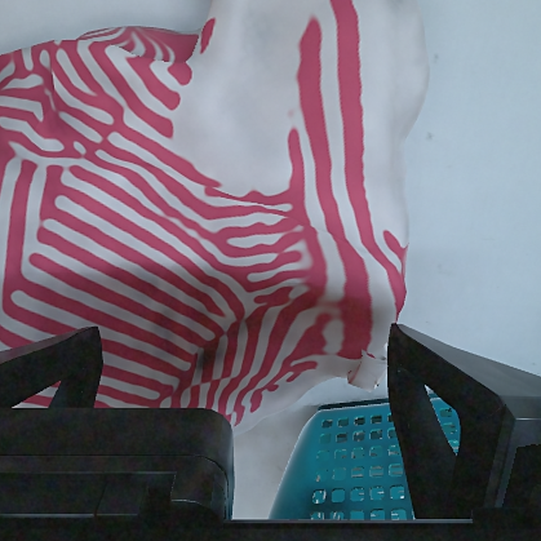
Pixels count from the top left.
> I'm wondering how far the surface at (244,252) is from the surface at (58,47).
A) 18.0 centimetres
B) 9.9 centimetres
B
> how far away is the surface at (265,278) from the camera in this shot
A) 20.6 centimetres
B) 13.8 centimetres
A
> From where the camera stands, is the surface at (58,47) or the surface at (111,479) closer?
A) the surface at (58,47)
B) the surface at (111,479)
B
